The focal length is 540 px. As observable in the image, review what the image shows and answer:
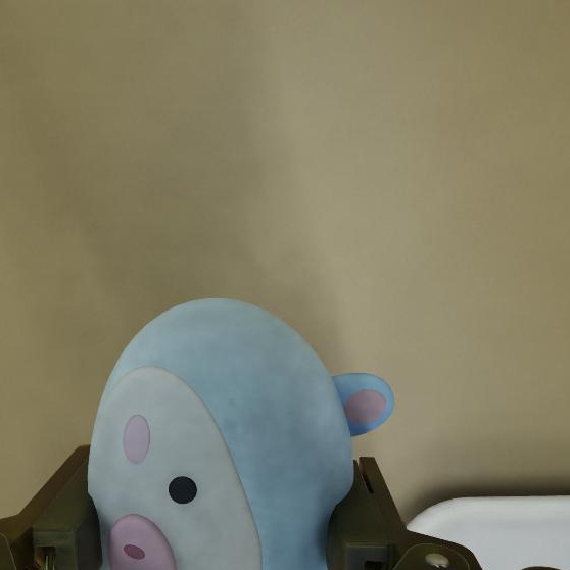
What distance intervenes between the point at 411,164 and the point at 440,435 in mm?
121

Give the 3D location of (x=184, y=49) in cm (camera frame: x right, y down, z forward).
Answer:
(-4.3, -9.8, 23.1)

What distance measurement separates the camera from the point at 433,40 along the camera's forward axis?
23.3 cm

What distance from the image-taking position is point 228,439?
0.374 feet

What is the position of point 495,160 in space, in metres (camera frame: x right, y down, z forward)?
(0.088, -0.051, 0.237)

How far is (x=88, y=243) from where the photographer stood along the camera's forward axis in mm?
236

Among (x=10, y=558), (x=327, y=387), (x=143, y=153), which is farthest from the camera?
(x=143, y=153)

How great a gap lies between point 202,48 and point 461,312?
0.16m

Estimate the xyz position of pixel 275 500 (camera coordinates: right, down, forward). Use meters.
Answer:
(-0.002, 0.048, 0.117)

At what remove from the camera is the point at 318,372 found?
0.14m

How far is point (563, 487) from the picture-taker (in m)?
0.25

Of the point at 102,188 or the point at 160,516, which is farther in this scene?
the point at 102,188

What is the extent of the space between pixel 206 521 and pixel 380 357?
144 mm

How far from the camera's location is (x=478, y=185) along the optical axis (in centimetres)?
23.7

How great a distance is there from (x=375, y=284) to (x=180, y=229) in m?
0.09

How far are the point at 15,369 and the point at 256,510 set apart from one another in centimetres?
17.2

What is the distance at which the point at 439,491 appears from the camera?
24.7 cm

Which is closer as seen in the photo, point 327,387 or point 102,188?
point 327,387

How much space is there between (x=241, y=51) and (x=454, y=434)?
0.19m

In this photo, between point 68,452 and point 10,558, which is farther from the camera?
point 68,452

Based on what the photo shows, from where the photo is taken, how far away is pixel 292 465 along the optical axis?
0.12 m

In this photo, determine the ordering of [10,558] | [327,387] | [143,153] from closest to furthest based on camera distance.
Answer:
[10,558], [327,387], [143,153]

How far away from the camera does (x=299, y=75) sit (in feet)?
0.76
